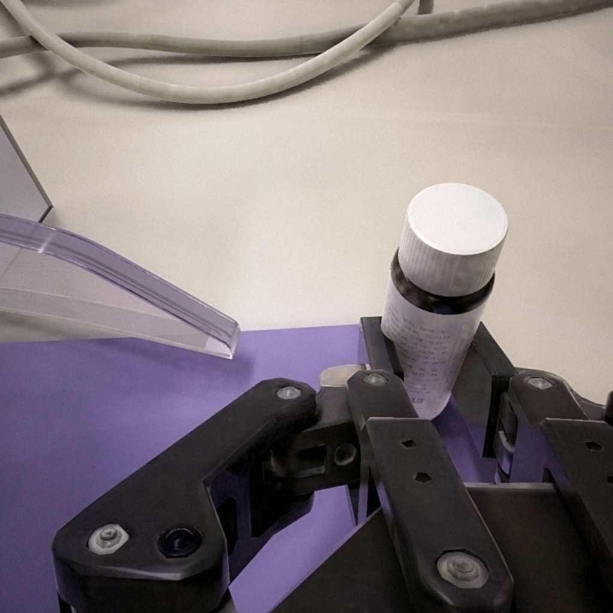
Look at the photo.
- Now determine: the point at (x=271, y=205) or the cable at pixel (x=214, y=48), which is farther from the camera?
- The cable at pixel (x=214, y=48).
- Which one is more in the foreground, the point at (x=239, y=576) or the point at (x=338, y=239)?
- The point at (x=239, y=576).
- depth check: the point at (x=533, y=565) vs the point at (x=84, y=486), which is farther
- The point at (x=84, y=486).
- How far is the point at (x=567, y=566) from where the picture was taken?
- Roughly 8.1 cm.
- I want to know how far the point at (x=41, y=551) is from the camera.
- Roughly 16.9 cm.
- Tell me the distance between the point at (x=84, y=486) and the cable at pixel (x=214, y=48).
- Roughly 21.5 cm.
